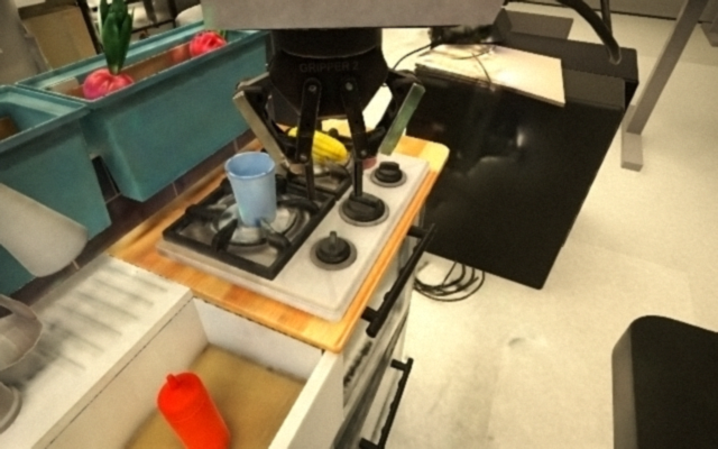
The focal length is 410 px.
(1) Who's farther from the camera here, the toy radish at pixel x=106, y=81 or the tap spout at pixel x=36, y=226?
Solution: The toy radish.
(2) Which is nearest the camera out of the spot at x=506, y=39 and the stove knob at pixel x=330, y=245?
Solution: The stove knob at pixel x=330, y=245.
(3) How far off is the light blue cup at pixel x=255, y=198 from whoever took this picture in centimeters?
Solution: ~41.1 centimeters.
